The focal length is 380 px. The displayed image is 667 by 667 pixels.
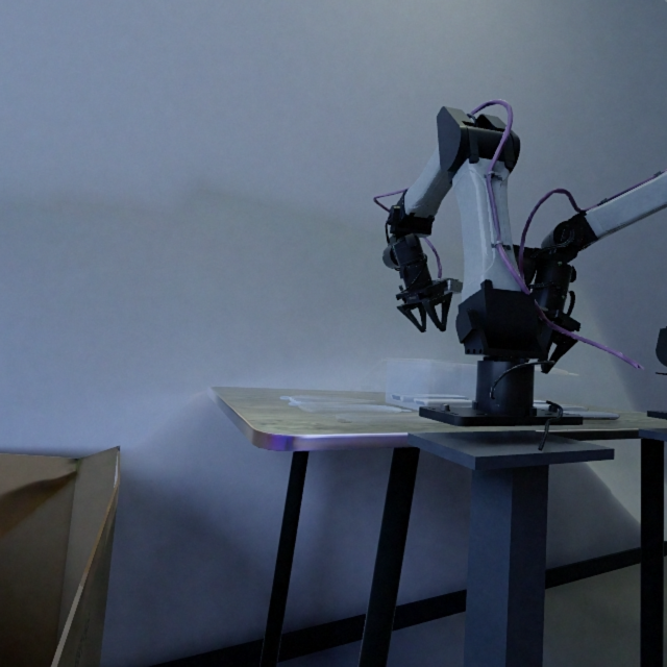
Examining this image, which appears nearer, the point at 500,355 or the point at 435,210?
the point at 500,355

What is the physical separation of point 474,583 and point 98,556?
0.417m

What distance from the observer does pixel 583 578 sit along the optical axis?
155.8 centimetres

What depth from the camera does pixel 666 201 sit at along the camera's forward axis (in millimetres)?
648

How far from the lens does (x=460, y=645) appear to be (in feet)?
3.724

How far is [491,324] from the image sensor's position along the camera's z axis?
0.435m

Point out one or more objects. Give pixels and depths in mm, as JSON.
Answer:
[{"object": "large clear silicone cover", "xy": [340, 417], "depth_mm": 565}]

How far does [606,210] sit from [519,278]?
0.370 meters

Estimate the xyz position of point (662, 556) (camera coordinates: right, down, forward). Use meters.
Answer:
(0.751, 0.508, 0.860)

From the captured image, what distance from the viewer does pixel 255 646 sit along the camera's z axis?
3.284 feet

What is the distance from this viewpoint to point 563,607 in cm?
136.0

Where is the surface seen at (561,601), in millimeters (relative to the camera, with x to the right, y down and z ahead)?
(840, 990, 1390)

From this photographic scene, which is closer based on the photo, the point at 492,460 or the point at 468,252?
the point at 492,460

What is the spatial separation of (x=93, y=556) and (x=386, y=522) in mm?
382

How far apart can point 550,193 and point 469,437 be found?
41.2 cm

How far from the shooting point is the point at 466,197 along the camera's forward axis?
51.7 cm

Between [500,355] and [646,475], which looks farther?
[646,475]

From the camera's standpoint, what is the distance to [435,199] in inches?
27.62
